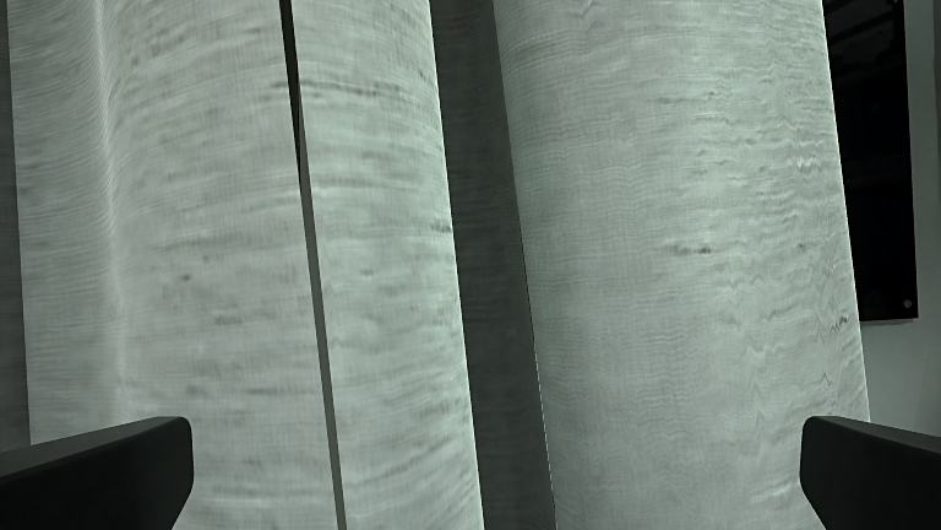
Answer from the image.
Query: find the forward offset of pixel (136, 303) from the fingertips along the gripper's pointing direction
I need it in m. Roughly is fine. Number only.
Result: 0.06
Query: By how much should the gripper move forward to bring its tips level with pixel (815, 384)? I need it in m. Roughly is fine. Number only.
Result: 0.13
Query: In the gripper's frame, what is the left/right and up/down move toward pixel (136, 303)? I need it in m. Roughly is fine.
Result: left by 0.08, up by 0.01
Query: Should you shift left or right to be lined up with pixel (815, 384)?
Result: right
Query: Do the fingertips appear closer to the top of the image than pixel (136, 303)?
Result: no
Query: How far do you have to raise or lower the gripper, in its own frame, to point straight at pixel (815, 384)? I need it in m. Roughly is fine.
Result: down by 0.03
